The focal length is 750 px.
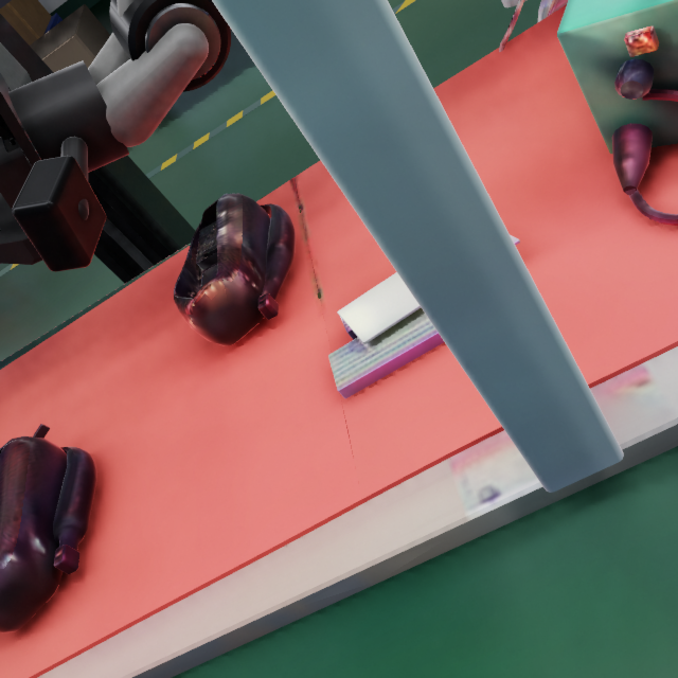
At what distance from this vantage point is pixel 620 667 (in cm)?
25.5

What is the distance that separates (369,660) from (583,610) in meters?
0.089

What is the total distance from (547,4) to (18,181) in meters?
0.367

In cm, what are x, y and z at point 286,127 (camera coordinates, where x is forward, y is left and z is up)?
(231.4, 16.1, 64.8)

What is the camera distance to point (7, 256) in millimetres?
442

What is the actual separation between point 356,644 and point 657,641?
0.119 meters

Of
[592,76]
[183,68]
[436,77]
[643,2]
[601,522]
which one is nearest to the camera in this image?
[601,522]

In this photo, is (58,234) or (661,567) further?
(58,234)

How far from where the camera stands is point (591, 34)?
0.336m

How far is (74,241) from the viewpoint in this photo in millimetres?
366

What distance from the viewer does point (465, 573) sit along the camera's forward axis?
0.307 meters

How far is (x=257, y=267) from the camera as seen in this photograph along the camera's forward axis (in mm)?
458

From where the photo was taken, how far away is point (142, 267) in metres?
1.062

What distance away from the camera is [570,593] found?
280mm

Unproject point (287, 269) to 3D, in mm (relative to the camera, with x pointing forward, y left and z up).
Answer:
(469, 32, 43)

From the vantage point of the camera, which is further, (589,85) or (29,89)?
(29,89)
